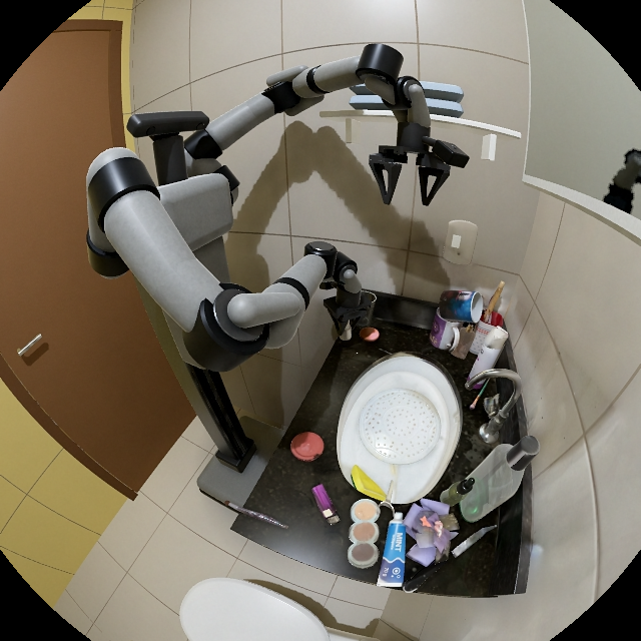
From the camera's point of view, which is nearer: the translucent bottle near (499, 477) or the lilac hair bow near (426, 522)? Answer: the translucent bottle
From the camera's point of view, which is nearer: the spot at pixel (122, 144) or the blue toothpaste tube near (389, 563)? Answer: the blue toothpaste tube near (389, 563)
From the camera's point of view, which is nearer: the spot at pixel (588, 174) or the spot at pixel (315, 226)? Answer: the spot at pixel (588, 174)
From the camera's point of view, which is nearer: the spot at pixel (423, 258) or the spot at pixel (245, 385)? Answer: the spot at pixel (423, 258)
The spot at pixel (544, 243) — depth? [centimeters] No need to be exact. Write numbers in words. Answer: forty-four centimetres
